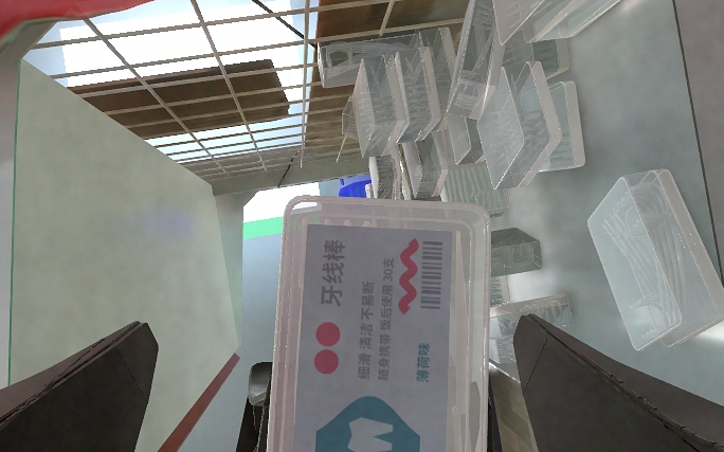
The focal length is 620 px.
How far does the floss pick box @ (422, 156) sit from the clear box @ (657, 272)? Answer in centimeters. 28 cm
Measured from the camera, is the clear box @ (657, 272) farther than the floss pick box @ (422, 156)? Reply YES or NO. NO
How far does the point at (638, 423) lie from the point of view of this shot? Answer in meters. 0.09 m
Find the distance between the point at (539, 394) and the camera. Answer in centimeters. 13 cm
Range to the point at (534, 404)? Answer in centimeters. 14 cm
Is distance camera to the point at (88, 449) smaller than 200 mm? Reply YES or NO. YES
